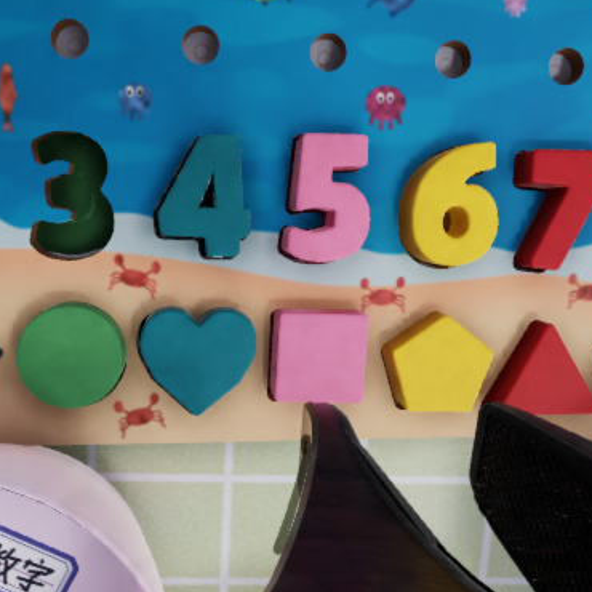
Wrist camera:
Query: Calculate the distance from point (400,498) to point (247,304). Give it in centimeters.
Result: approx 9.9 centimeters
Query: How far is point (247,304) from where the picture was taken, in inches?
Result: 6.3 inches.
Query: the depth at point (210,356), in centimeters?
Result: Around 15.4 centimeters.
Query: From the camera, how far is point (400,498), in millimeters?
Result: Depth: 69 millimeters.
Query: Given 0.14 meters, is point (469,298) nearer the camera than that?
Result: No.
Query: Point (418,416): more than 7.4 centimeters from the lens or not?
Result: Yes.
